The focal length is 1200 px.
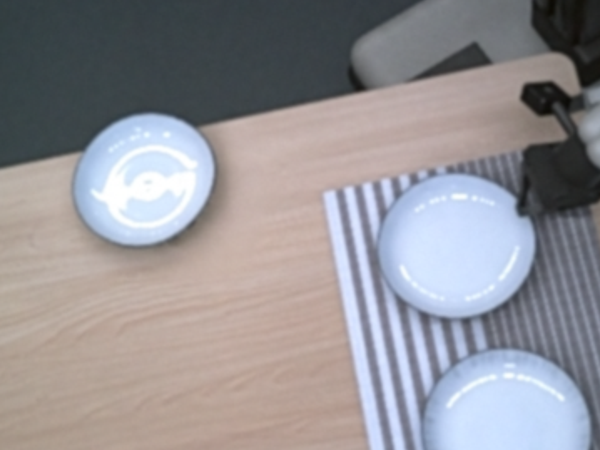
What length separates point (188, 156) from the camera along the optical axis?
1496 mm

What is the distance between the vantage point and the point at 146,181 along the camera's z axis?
1.492 m

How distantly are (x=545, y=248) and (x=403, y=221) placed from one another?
0.167 meters

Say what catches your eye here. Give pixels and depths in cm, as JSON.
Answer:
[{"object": "white bowl", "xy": [478, 412], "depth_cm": 131.9}]

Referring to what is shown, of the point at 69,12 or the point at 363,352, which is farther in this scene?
the point at 69,12

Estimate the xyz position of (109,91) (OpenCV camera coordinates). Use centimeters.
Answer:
(-37.6, -26.4, 236.1)

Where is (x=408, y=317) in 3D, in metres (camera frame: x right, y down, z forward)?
(0.125, 0.106, 1.381)

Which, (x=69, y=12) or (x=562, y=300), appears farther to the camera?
(x=69, y=12)

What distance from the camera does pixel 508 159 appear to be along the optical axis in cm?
143.7

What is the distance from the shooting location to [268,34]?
2.352 meters

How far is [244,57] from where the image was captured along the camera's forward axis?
7.677ft

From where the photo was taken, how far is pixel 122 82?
2.363 meters

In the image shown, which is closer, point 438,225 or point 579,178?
point 579,178

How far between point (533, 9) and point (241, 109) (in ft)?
1.985

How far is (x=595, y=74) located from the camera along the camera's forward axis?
194.3 centimetres

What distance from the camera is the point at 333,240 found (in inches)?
56.42

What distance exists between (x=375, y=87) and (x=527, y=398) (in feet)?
2.844

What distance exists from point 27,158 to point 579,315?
131.7 cm
